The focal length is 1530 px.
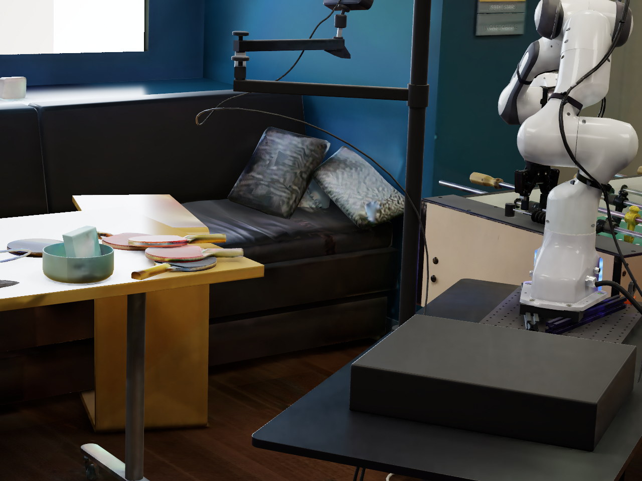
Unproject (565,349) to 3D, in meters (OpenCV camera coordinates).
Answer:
(0.452, 0.203, 2.836)

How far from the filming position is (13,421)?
4.87m

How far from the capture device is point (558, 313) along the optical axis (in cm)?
322.7

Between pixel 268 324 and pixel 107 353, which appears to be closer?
pixel 107 353

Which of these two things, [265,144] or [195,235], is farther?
[265,144]

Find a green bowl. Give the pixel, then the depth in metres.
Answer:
(78, 266), 3.517 metres

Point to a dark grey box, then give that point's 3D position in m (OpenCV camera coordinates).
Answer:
(536, 380), at (0.373, 0.243, 2.657)

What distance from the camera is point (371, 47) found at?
573.3 centimetres

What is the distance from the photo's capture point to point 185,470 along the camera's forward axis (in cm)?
451.1

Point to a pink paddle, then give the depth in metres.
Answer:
[183, 256], 3.730 metres

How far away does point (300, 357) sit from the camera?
221.10 inches

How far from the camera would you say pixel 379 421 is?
2.68m

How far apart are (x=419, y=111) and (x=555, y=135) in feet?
1.12

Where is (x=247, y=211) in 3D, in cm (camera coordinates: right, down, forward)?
(-27.4, -10.7, 568.4)

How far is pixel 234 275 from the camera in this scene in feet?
12.29

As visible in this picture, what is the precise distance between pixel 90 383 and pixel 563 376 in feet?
8.81

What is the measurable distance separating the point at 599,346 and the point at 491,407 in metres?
0.34

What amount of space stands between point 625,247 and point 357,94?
3.155ft

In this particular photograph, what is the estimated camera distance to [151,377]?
4.78 metres

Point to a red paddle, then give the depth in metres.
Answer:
(171, 239), 3.843 metres

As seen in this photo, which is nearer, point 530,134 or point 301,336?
point 530,134
